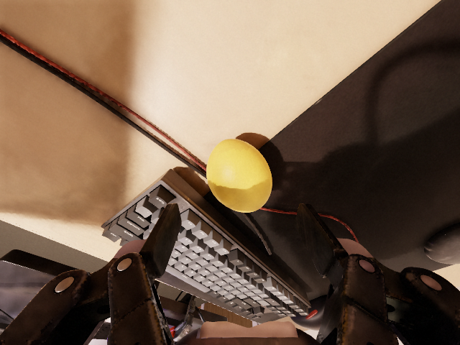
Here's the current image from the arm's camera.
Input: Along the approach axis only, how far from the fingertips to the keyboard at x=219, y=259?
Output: The axial distance from the jaws to the keyboard at x=219, y=259 is 2.0 cm.
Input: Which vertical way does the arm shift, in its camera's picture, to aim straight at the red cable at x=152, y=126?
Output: To point straight at the red cable at x=152, y=126, the robot's hand shifts in its camera picture up.
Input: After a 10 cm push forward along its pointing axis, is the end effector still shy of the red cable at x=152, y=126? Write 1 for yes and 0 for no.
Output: 0
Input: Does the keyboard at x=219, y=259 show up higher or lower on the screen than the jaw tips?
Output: The keyboard at x=219, y=259 is lower in the shot.
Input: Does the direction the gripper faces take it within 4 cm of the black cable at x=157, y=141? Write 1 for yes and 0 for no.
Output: 0
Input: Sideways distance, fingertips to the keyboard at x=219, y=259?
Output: Measured sideways from the fingers, the position of the keyboard at x=219, y=259 is 2.0 cm to the left.
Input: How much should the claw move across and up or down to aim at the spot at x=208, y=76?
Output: The sideways and vertical offset from the gripper's axis to the spot at x=208, y=76 is 2.4 cm to the left and 9.1 cm up.
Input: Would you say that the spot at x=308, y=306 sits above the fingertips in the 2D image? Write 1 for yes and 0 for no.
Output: 0.
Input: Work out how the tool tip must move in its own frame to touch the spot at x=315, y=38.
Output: In gripper coordinates, the offset from the fingertips to the spot at x=315, y=38 is 5.9 cm to the right, 11.5 cm up and 5.2 cm forward.
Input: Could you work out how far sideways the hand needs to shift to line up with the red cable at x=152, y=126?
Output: Measured sideways from the fingers, the position of the red cable at x=152, y=126 is 8.1 cm to the left.
